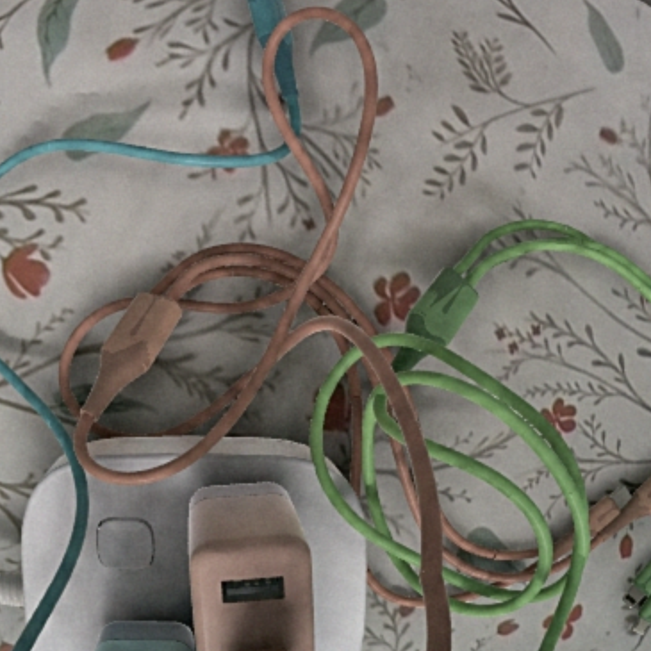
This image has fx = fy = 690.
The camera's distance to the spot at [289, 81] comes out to 19.9 cm.
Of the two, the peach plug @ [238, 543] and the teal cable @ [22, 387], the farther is the teal cable.
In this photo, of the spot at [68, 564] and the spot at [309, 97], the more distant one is the spot at [309, 97].
